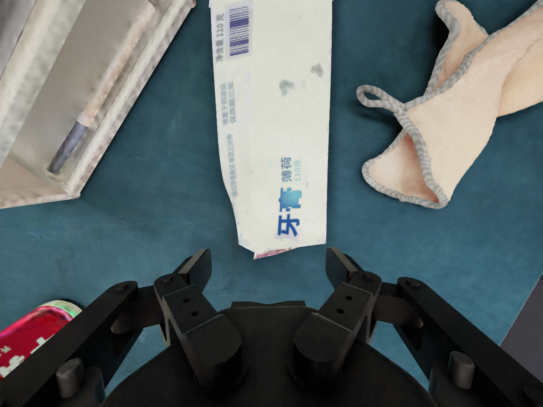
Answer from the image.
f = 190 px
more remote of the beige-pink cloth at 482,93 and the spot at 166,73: the spot at 166,73
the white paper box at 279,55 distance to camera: 137 millimeters
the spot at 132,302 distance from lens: 86 millimeters
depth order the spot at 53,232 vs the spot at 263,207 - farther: the spot at 53,232
